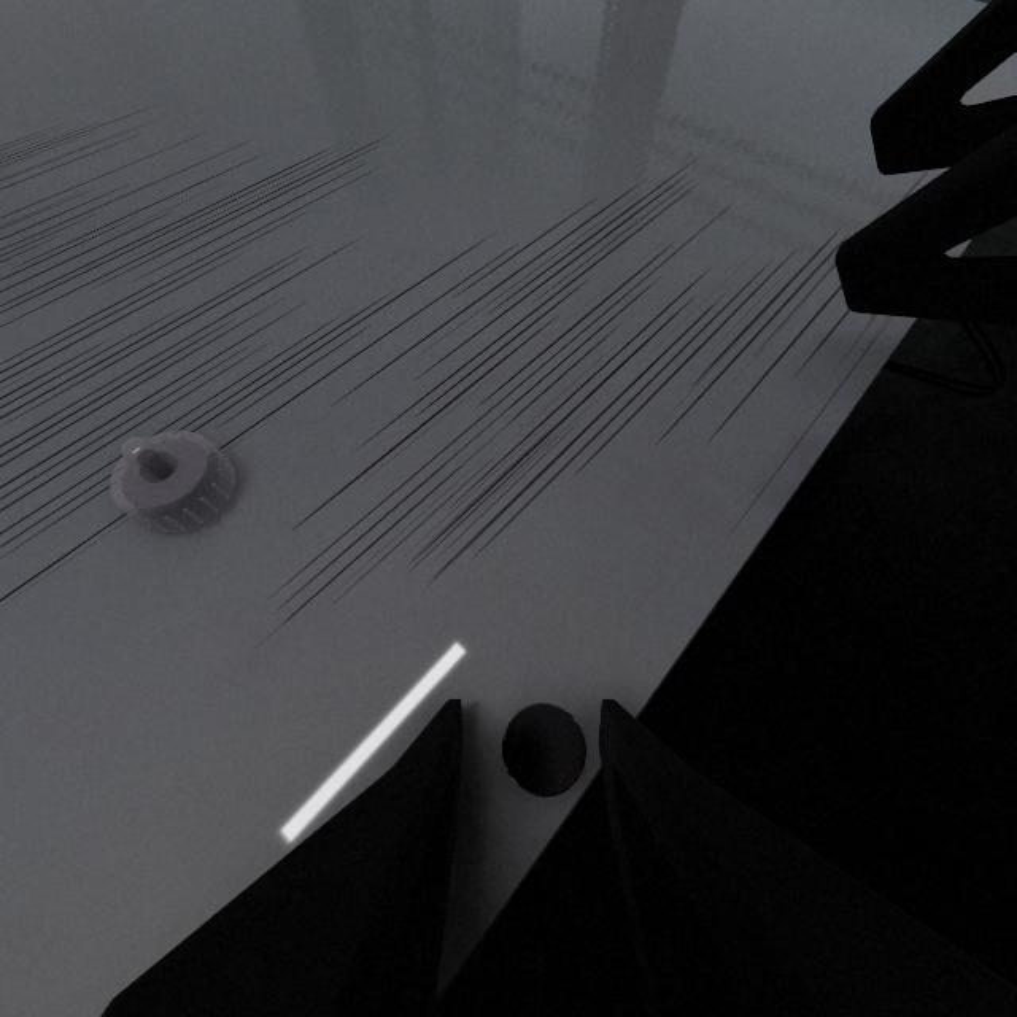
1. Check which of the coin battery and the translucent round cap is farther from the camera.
the translucent round cap
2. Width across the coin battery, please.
2.0 cm
